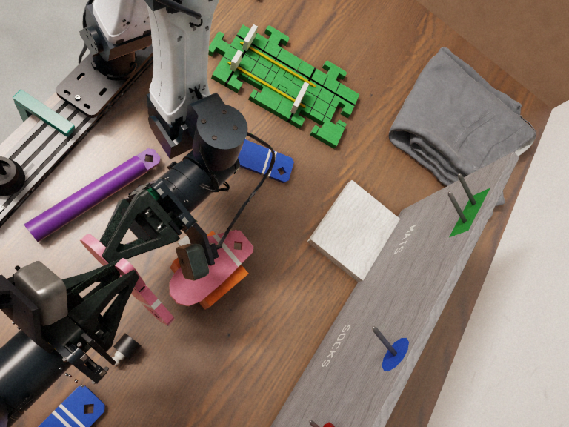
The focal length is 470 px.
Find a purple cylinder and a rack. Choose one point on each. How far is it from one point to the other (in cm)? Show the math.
Purple cylinder: at (44, 219), depth ≈ 67.4 cm
Rack: at (384, 318), depth ≈ 62.9 cm
Gap across the image ≈ 49.6 cm
Depth gap = 67.4 − 62.9 = 4.5 cm
Total distance = √(gap across the image² + depth gap²) = √(49.6² + 4.5²) = 49.8 cm
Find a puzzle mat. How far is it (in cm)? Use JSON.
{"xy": [322, 106], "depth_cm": 89.3}
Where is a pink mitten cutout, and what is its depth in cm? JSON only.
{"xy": [164, 314], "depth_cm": 54.3}
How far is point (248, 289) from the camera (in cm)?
76.8
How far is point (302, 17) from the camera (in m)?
0.956
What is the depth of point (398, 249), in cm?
76.5
